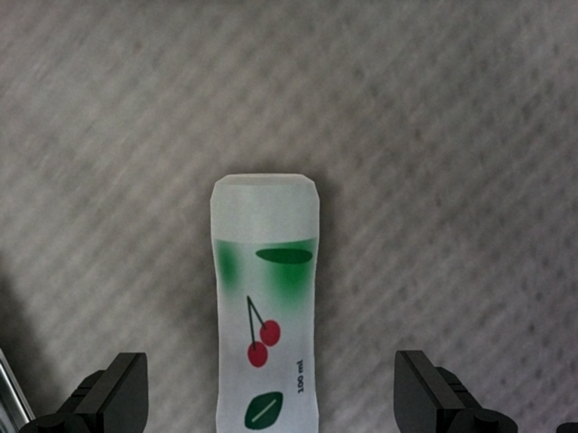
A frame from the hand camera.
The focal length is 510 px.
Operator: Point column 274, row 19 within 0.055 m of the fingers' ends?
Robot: No.
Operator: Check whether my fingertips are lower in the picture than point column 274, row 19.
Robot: Yes.
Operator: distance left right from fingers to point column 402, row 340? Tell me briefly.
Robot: Around 0.050 m to the right.
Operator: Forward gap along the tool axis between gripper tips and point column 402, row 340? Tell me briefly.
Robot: About 0.046 m, forward only.
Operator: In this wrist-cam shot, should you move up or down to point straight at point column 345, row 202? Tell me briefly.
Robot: Up in the wrist-cam view.
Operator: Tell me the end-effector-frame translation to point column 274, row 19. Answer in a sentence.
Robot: It's 0.001 m to the right, 0.114 m up and 0.046 m forward.
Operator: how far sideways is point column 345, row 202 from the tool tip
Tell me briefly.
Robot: Probably 0.027 m to the right.
